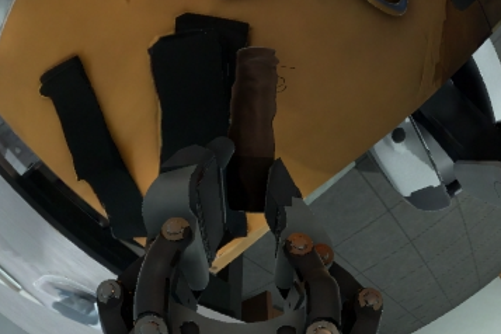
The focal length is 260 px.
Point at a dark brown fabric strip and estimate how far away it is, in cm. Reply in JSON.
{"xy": [254, 162], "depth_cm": 12.6}
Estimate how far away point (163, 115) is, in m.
0.25
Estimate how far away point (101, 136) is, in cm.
25.9
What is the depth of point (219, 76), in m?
0.23
